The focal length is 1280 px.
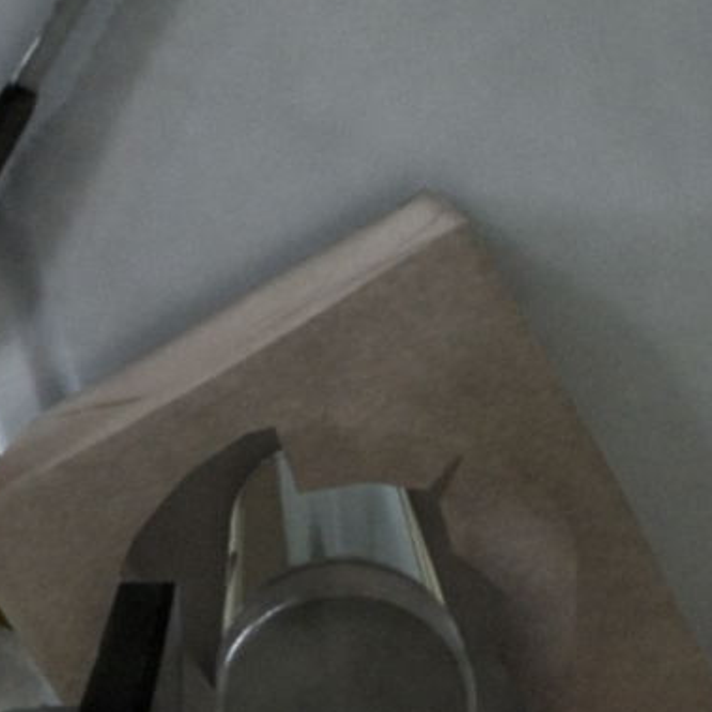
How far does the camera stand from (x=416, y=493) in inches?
12.08

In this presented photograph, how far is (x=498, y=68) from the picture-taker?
0.290 meters

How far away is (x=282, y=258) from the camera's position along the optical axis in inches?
11.61

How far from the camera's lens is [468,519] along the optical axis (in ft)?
0.779

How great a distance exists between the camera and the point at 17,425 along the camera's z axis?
298 millimetres

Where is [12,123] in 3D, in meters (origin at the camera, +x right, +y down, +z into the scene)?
(-0.073, -0.049, 0.267)

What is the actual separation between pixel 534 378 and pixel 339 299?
37mm

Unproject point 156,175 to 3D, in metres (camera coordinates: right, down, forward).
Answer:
(-0.045, -0.041, 0.289)

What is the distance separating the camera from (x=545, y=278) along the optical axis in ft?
0.985

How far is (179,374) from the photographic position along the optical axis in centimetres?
24.4

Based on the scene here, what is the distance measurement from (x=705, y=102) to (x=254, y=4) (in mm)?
103

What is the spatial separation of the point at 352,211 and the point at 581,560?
10.2 cm

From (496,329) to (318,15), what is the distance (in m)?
0.099

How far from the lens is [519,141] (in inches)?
11.55

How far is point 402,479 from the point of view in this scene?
0.232 meters

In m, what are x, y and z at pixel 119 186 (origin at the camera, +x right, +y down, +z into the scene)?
(-0.054, -0.039, 0.289)

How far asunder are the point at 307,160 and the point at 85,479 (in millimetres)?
101

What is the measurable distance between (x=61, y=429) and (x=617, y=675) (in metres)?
0.119
